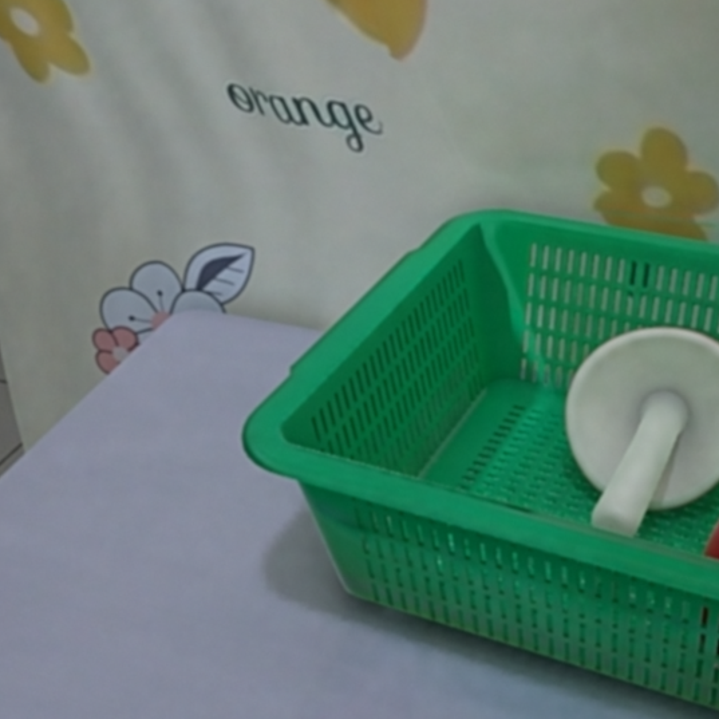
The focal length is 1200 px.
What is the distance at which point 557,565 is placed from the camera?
0.484 meters

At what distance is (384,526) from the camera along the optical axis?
523 millimetres

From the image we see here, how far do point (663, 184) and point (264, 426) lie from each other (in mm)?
275

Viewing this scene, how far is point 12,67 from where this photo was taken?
2.637ft

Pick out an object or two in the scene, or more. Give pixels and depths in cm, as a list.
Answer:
- green basket (380,383): 60.5 cm

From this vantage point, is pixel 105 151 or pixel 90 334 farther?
pixel 90 334

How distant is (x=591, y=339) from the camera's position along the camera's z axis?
0.687m

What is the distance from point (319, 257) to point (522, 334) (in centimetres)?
14.9

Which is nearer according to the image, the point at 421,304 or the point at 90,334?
the point at 421,304

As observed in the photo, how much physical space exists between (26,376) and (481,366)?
0.416 m

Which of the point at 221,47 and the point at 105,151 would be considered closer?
the point at 221,47

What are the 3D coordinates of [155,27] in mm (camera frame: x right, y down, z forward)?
(-118, -192, 736)

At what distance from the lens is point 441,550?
515mm

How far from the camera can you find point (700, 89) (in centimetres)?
60.9

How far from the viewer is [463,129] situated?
686mm

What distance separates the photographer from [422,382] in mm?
647

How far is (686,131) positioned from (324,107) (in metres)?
0.209

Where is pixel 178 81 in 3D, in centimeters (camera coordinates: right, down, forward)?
(-10.7, -16.6, 75.1)
